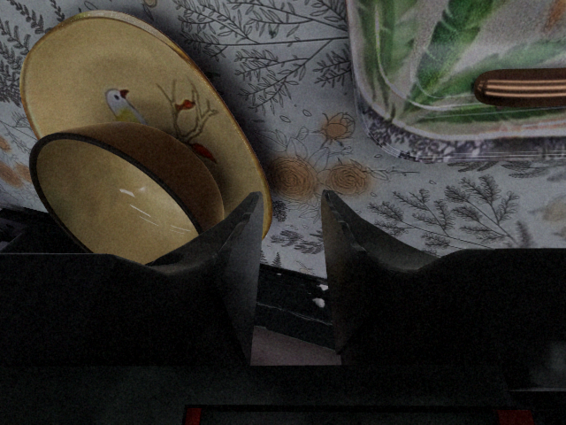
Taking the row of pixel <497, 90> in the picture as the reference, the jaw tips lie below it.
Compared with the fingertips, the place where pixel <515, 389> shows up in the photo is lower.
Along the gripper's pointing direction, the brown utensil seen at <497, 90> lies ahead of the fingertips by 3.8 cm.
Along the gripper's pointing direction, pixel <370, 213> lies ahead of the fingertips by 3.6 cm.
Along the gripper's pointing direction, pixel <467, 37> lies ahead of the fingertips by 5.8 cm.
